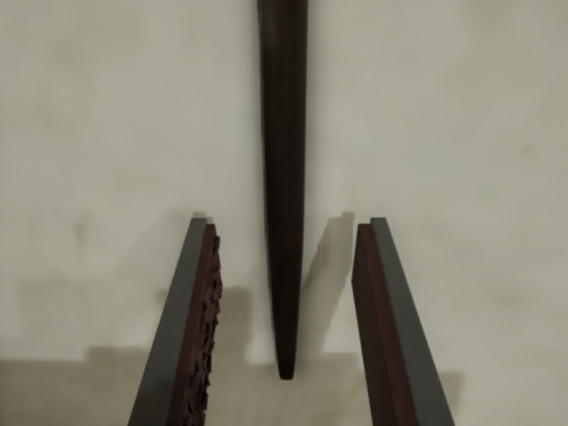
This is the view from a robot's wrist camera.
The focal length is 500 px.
The dark brown tapered rod at (x=280, y=149) lies at roughly 12.1 centimeters from the camera.
Comparing pixel (x=209, y=309) with pixel (x=394, y=402), the object at greater depth is pixel (x=209, y=309).
The range from the camera to pixel (x=397, y=383) is 8.0 centimeters.
As the crow flies, the dark brown tapered rod at (x=280, y=149) to pixel (x=394, y=282) is 4.4 centimeters.
